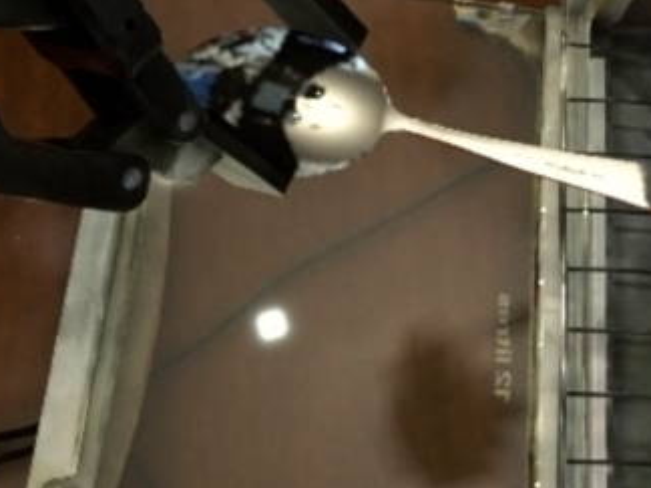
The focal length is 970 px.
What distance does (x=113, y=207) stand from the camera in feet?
0.743

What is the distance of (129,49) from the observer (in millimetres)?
215

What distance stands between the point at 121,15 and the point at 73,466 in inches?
6.70

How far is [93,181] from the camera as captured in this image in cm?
22.1

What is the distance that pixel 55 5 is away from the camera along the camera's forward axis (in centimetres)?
20.8

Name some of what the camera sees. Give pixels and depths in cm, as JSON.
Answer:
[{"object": "metal spoon", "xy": [318, 121], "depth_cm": 27.0}]

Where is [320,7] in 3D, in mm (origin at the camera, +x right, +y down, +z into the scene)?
(-2, -64, 262)

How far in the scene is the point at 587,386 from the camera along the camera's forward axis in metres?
0.342

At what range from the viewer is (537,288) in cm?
35.7

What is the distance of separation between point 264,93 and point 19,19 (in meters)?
0.083

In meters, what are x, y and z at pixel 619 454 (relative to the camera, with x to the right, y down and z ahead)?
(0.104, 0.075, 0.342)

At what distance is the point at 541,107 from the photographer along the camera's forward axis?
0.375 m

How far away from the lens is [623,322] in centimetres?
35.4
